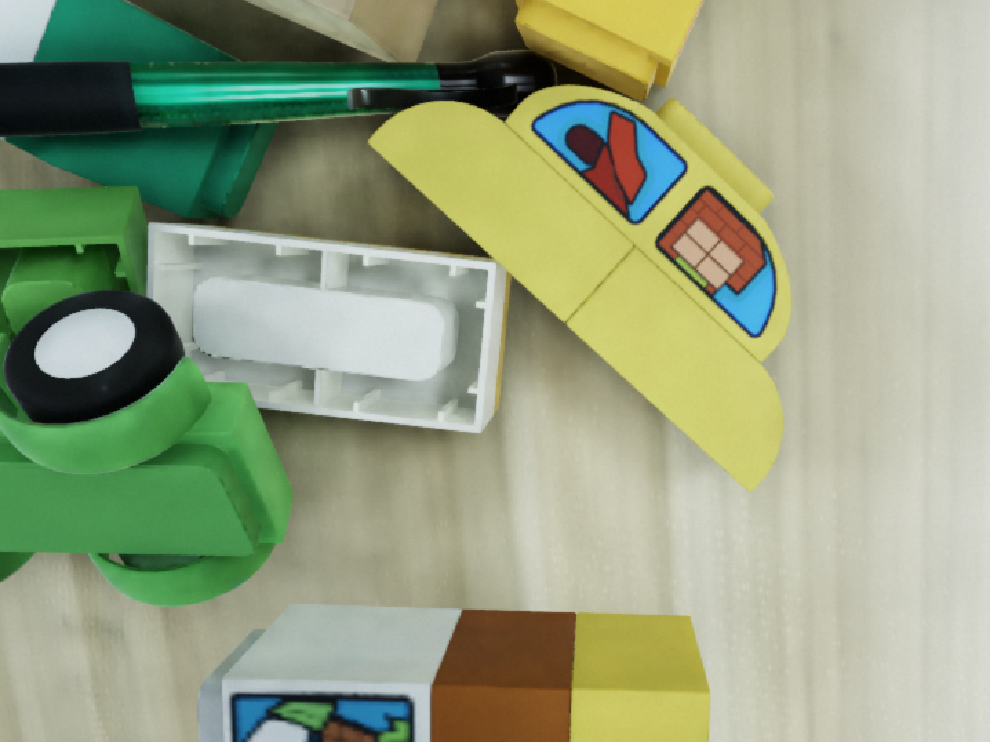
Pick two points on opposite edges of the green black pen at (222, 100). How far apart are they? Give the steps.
Actual size ≈ 1.0 cm
Edges: (222, 62), (223, 124)
Size in pixels = √((223 - 222)² + (124 - 62)²) = 62 px
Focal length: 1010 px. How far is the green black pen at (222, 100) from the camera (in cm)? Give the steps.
Distance from the camera = focal length · actual size / size in pixels = 1010 · 1.0 / 62 = 16.3 cm
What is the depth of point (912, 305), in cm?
21.8
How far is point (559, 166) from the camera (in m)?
0.18
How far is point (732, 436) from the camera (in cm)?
19.1
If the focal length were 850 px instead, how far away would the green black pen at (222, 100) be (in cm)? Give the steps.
Distance from the camera = focal length · actual size / size in pixels = 850 · 1.0 / 62 = 13.7 cm
